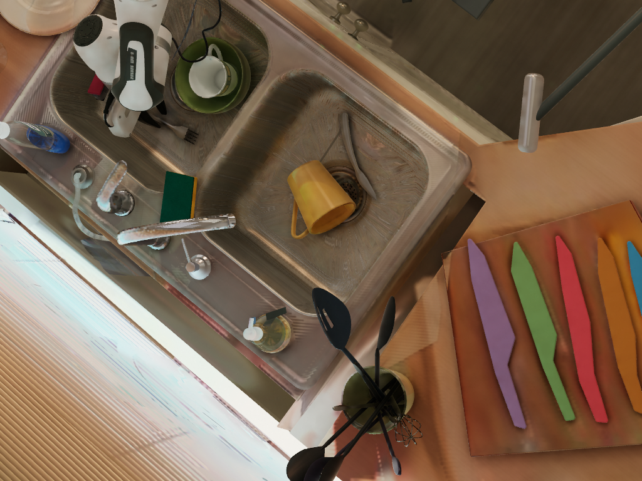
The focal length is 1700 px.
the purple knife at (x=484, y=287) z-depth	3.1 metres.
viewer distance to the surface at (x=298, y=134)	3.4 metres.
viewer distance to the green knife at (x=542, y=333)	3.1 metres.
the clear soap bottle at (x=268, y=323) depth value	3.2 metres.
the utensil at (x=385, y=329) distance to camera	2.9 metres.
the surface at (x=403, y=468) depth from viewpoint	3.2 metres.
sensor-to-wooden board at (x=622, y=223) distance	3.0 metres.
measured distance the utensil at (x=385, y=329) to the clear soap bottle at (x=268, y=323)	0.3 metres.
